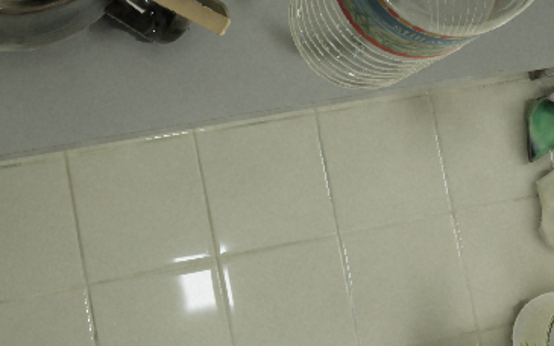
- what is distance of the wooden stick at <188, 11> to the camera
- 31.8 cm
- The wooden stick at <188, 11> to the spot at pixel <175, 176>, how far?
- 60.3 cm
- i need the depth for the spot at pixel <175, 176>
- 91.6 cm
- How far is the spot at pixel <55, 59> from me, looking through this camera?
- 43.7 cm
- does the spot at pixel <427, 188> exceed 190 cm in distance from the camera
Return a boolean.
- False
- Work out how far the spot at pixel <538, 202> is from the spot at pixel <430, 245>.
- 11.4 cm
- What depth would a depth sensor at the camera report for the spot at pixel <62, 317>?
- 89.4 cm
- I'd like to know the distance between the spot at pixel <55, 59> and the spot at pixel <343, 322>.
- 54.9 cm
